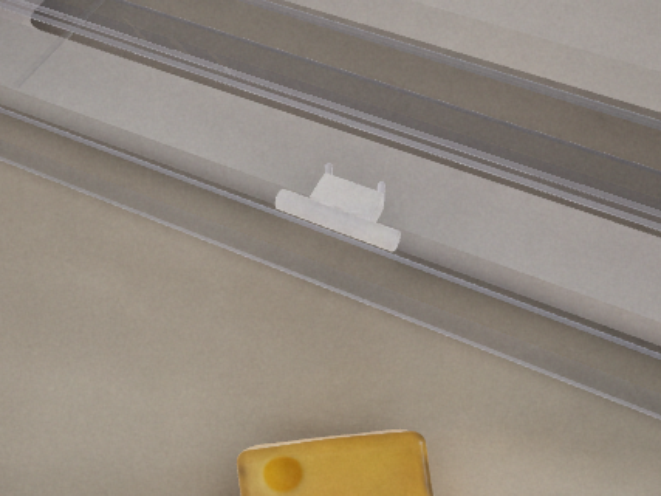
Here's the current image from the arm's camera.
Give me the depth of the point at (64,253).
~21.8 centimetres.
Give me the depth of the point at (106,268).
~21.5 centimetres.
Give me the depth of the point at (363,471).
~13.7 centimetres.
